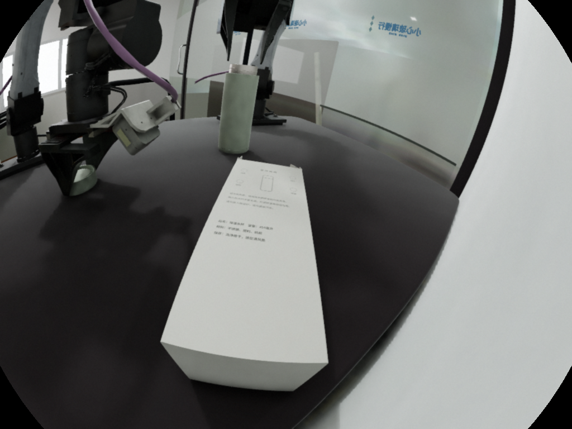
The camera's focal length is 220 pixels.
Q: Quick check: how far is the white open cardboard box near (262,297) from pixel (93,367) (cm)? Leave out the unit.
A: 13.3
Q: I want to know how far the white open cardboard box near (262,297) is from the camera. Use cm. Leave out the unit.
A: 9.2
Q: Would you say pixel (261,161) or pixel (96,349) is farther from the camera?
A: pixel (261,161)
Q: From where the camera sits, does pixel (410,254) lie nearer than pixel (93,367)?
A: No.
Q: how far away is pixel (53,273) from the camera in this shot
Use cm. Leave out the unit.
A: 11.9
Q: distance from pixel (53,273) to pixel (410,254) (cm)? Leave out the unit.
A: 39.0
